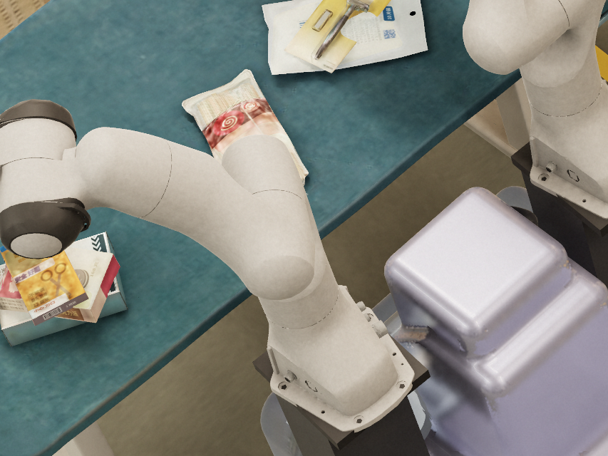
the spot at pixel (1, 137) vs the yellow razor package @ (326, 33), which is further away the yellow razor package @ (326, 33)
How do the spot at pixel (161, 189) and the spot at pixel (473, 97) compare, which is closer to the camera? the spot at pixel (161, 189)
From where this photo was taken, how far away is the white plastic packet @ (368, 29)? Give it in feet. ~15.0 feet
